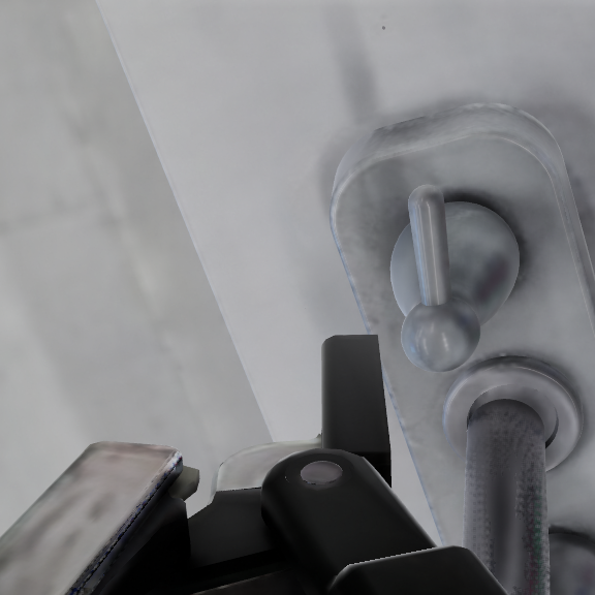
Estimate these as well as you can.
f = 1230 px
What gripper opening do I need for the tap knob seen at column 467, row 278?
3 cm

